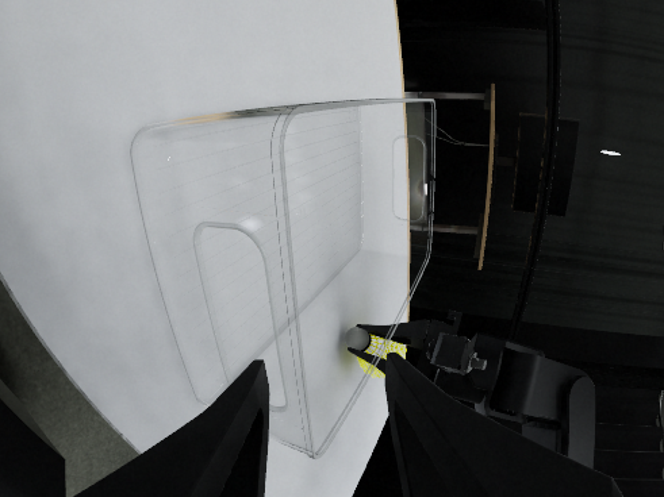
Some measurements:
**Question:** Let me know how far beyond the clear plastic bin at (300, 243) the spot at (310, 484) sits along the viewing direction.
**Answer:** 10.5 cm

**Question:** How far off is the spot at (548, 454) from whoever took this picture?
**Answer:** 4.4 cm

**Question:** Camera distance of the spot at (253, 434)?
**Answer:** 8.8 cm

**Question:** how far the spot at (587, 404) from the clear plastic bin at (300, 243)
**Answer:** 31.9 cm

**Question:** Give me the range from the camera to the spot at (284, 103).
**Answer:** 21.7 cm

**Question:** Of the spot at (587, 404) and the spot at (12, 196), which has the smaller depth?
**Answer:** the spot at (12, 196)

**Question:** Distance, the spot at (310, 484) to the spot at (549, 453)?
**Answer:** 40.7 cm

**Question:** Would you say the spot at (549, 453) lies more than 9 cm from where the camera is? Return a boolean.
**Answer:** false

